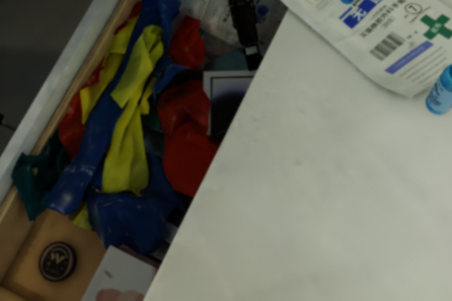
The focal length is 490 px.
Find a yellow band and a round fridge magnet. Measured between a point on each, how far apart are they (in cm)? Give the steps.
Yellow band: at (121, 156), depth ≈ 73.0 cm
Round fridge magnet: at (54, 262), depth ≈ 76.5 cm
Difference in the image plane ≈ 20.4 cm
Depth difference = 76.5 − 73.0 = 3.5 cm
Distance = √(difference in the image plane² + depth difference²) = √(20.4² + 3.5²) = 20.7 cm
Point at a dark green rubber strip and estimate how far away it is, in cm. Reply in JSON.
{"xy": [54, 161], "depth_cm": 77.3}
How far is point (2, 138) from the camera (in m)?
1.66
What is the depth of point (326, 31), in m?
0.62
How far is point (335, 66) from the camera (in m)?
0.61
